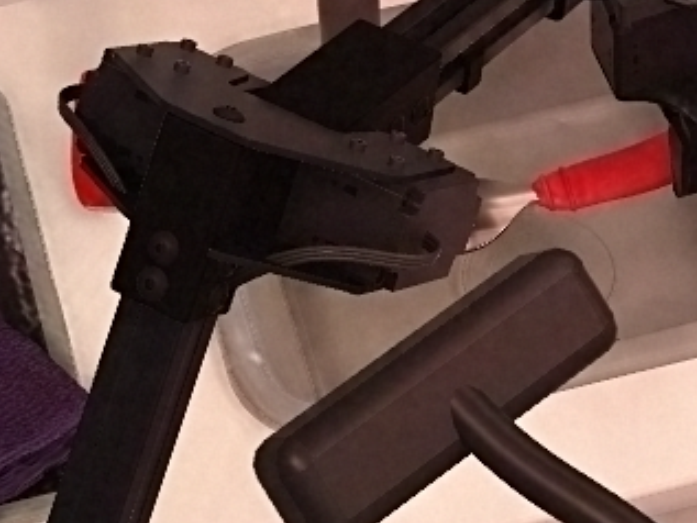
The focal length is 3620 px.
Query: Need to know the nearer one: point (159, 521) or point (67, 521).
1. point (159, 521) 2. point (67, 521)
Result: 2
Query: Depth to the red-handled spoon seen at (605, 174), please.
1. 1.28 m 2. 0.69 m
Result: 1
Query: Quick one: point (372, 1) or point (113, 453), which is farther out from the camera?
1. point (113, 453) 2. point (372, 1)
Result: 2
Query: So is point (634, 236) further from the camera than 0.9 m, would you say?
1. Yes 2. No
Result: 1
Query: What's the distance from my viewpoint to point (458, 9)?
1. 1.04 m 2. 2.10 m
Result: 1
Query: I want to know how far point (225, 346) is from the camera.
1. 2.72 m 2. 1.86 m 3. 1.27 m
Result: 3
